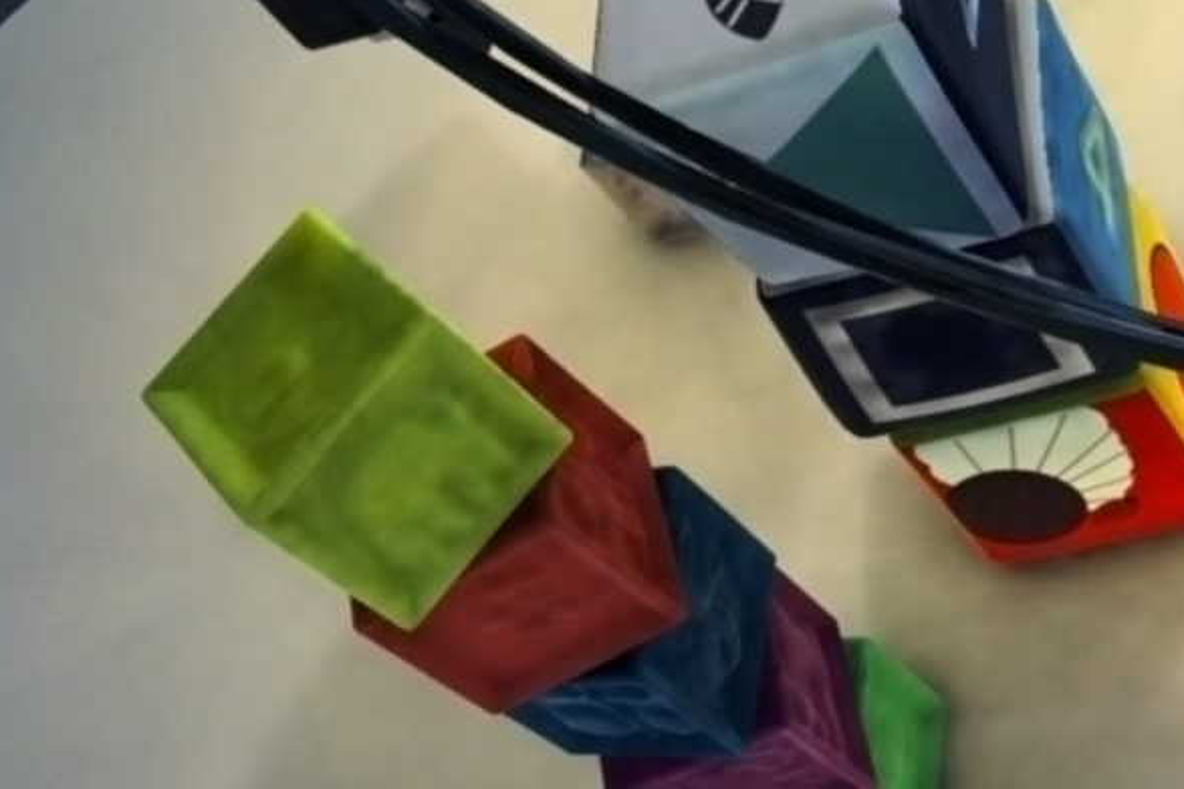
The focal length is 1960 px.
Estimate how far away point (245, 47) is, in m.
0.96
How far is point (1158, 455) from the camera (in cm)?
54.4
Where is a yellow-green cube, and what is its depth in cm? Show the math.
Pixel: (396, 509)
Opposite edges: (214, 310), (485, 543)
Size in pixels = √((485 - 214)² + (543 - 310)²) = 357 px
True size ≈ 7.5 cm
Distance from the camera = focal length · true size / size in pixels = 1960 · 7.5 / 357 = 41.2 cm
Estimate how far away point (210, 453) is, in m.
0.39
